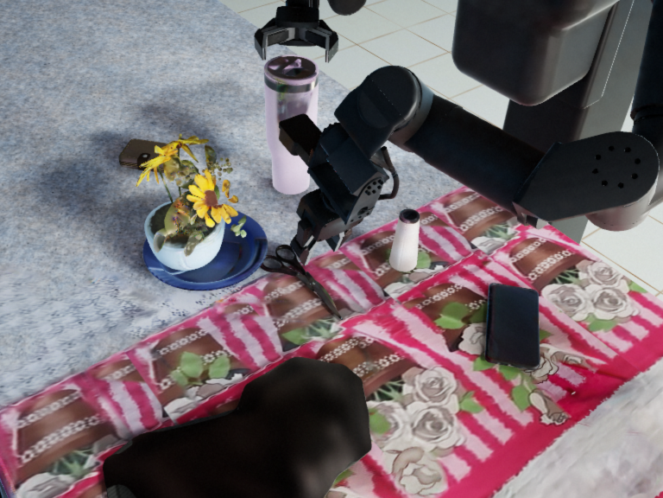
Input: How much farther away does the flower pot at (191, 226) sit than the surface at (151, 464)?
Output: roughly 220 millimetres
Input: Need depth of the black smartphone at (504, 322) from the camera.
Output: roughly 1098 millimetres
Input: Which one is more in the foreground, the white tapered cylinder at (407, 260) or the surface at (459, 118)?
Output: the surface at (459, 118)
